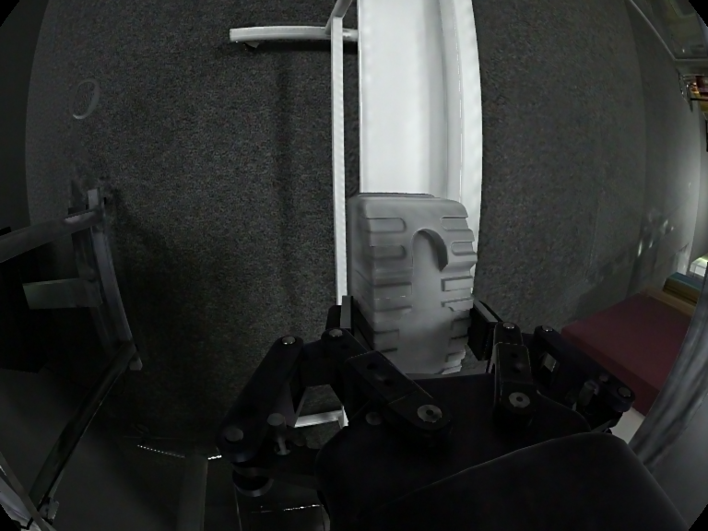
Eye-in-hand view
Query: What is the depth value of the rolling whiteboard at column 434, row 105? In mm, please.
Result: Relative to the camera, the rolling whiteboard at column 434, row 105 sits at a depth of 211 mm.
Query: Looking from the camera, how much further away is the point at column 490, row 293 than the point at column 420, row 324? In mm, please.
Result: The offset in depth of the point at column 490, row 293 relative to the point at column 420, row 324 is 1024 mm.
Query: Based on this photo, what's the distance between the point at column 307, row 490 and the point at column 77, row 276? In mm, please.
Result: The point at column 307, row 490 and the point at column 77, row 276 sit about 1499 mm from each other.
